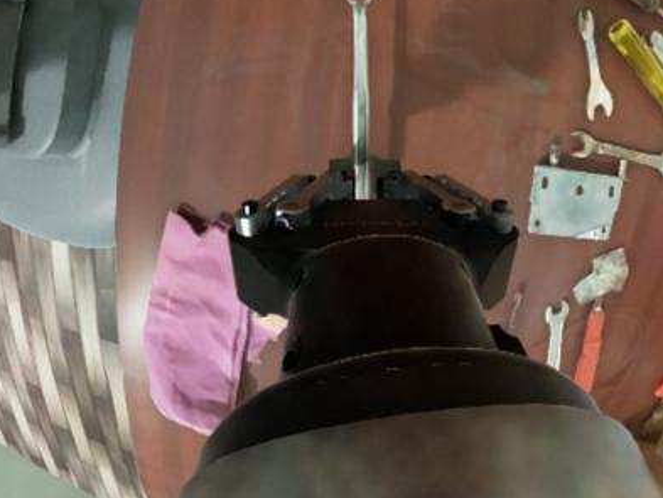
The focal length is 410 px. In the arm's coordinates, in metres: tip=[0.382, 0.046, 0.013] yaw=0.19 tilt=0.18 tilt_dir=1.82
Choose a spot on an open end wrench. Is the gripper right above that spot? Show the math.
Open end wrench: at (596, 97)
Where the gripper would land: (358, 150)
Error right in the picture ≈ 0.179 m
Error up in the picture ≈ 0.046 m
Picture right, in the arm's axes = (cos(yaw), sin(yaw)) = (cos(0.19), sin(0.19)) = (0.982, 0.189)
Picture up, in the arm's axes = (-sin(yaw), cos(yaw)) = (-0.189, 0.982)
Move = error right · picture right + error up · picture up = 0.179 · (0.982, 0.189) + 0.046 · (-0.189, 0.982) = (0.167, 0.079) m
New position = tip + move = (0.382, 0.046) + (0.167, 0.079) = (0.549, 0.125) m
Distance to move = √(0.167² + 0.079²) = 0.185 m
Lined up (within 0.02 m)? 0.185 ≥ 0.02, so no
